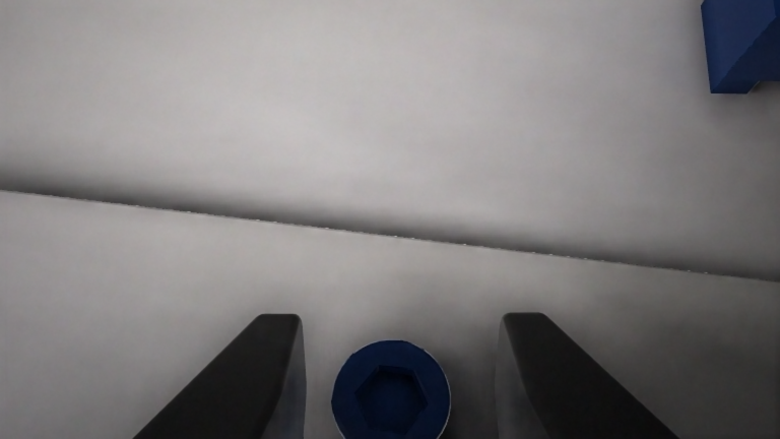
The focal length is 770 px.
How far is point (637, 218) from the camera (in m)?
0.116
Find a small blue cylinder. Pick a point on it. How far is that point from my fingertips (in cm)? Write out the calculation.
Where the fingertips would meet: pixel (400, 355), depth ~ 7.8 cm
Small blue cylinder: pixel (372, 393), depth ~ 8.6 cm
Forward = object depth - fingertip depth = 8.6 - 7.8 = 0.8 cm
Right of the fingertips ~ -0.3 cm
Down from the fingertips ~ 0.5 cm
Total distance = sqrt(forward**2 + right**2 + down**2) = sqrt(0.8**2 + (-0.3)**2 + 0.5**2) = 1.0 cm
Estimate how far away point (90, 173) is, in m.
0.119
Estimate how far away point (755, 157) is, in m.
0.119
